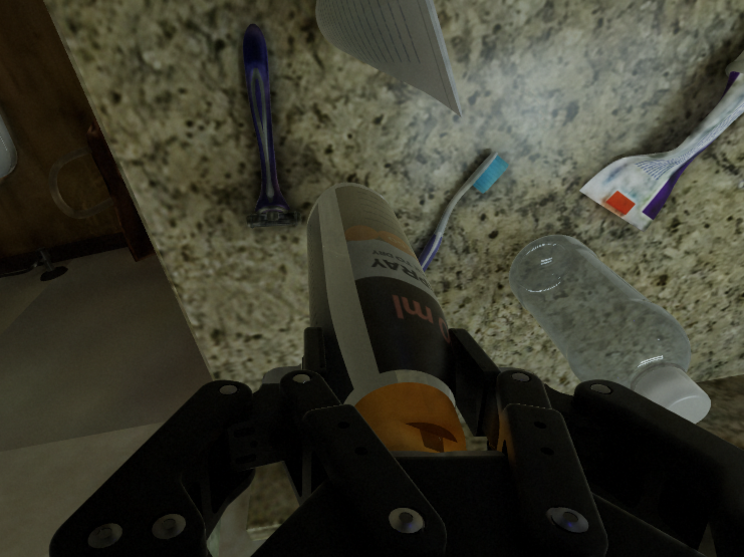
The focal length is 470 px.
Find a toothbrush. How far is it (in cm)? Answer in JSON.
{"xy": [487, 170], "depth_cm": 31.4}
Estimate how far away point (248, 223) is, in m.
0.33
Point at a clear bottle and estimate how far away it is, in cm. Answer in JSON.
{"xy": [609, 312], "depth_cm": 26.0}
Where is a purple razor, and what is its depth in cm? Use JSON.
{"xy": [276, 200], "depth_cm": 31.6}
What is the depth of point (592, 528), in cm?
7.2
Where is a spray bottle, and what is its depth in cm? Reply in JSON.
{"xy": [407, 318], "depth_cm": 15.4}
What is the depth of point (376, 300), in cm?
15.9
